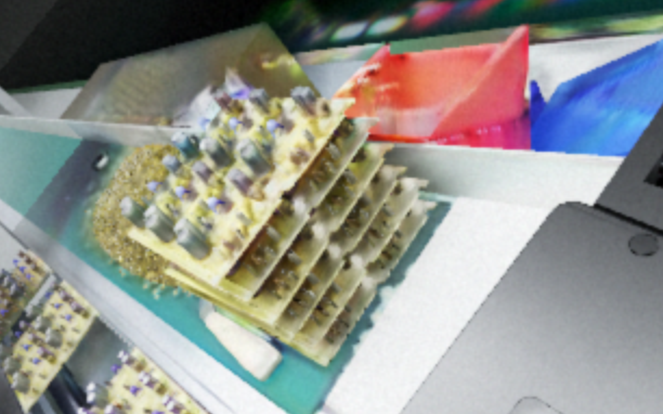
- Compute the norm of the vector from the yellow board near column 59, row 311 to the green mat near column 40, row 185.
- 18.9 inches
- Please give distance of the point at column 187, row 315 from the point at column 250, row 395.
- 5.3 inches
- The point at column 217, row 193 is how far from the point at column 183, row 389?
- 7.4 inches
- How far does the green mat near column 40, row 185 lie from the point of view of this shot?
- 41.1 inches
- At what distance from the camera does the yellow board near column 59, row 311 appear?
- 26.4 inches
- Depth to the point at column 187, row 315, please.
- 20.2 inches
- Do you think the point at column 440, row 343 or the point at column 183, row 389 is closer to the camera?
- the point at column 440, row 343
